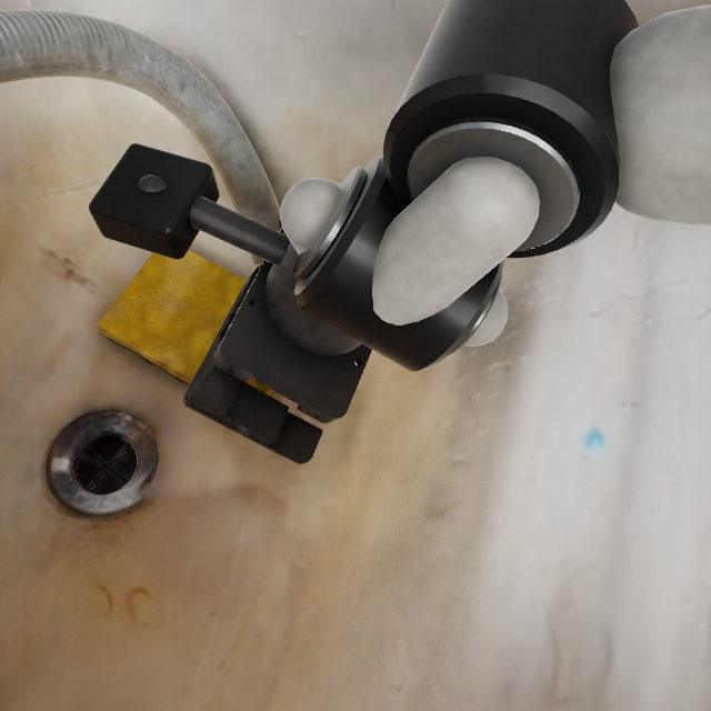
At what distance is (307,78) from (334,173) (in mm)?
65

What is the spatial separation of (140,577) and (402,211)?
10.95 inches

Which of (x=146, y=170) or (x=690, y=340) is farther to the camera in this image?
(x=146, y=170)

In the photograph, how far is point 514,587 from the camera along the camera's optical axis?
201mm

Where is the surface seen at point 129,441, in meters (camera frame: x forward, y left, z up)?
(0.419, 0.136, -0.052)

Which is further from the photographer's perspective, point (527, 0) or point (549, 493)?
point (549, 493)

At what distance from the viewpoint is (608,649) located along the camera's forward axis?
0.615ft

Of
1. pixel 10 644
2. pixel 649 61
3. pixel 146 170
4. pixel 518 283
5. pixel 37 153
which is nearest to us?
pixel 649 61

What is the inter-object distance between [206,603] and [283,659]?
0.189ft

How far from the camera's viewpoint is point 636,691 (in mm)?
180

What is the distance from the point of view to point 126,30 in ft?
1.041

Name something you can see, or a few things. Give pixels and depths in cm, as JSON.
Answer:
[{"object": "grey ribbed drain hose", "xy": [124, 48], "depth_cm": 31.4}]

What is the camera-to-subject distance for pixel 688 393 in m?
0.213

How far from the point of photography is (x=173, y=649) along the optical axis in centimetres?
36.8

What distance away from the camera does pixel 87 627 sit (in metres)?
0.370

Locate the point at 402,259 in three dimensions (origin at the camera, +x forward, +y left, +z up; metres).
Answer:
(0.195, -0.013, 0.027)

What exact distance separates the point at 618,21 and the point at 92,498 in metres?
0.352

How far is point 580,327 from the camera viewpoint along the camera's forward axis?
0.770 ft
